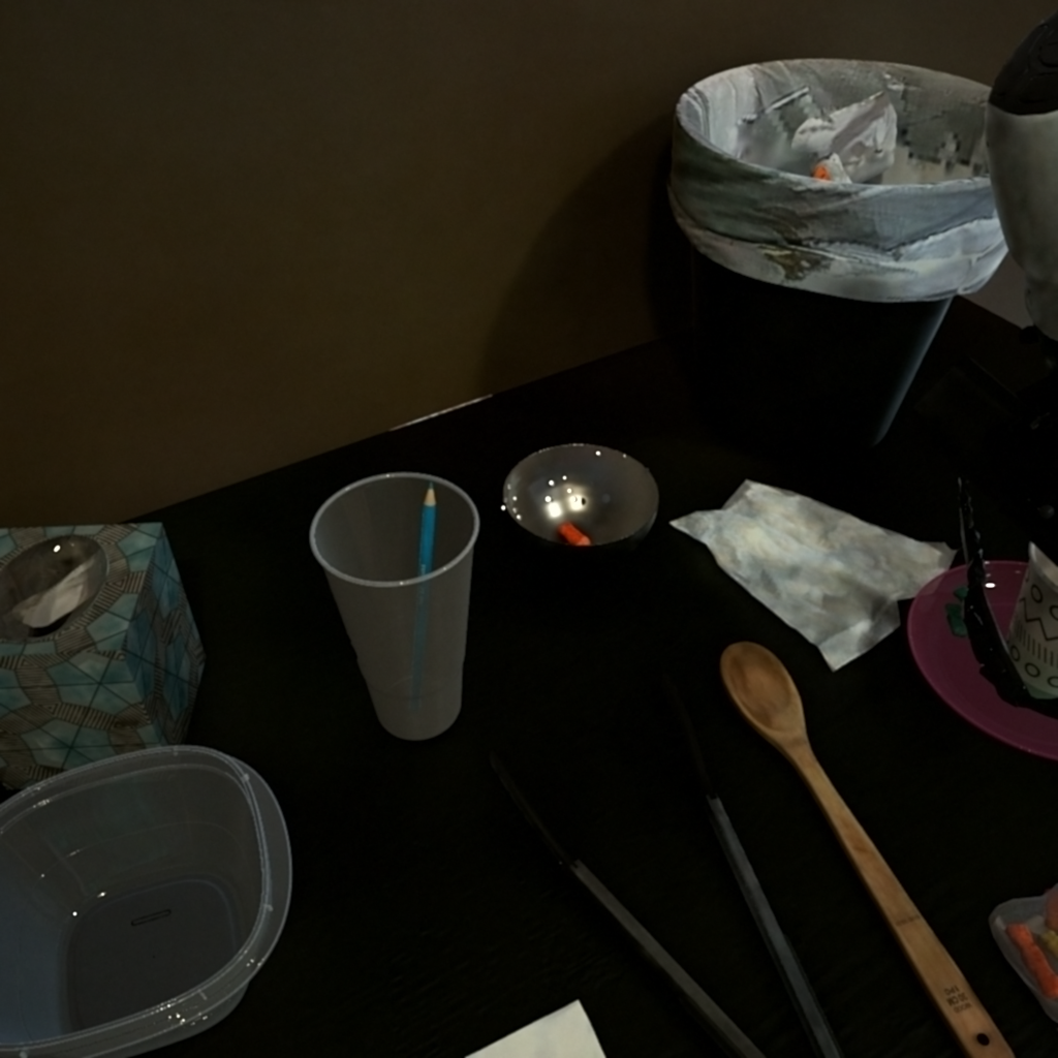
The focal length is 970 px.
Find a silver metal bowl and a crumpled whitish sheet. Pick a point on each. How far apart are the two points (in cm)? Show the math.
Silver metal bowl: at (556, 497), depth ≈ 82.0 cm
Crumpled whitish sheet: at (805, 558), depth ≈ 78.2 cm
Difference in the image plane ≈ 20.5 cm
Depth difference = 82.0 − 78.2 = 3.8 cm
Straight-line distance = √(difference in the image plane² + depth difference²) = √(20.5² + 3.8²) = 20.8 cm
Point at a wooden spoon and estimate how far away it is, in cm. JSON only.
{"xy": [741, 679], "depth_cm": 68.8}
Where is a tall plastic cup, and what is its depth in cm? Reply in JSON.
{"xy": [415, 624], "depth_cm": 56.5}
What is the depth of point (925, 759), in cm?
64.9
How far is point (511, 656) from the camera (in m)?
0.72
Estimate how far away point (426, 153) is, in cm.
78.8
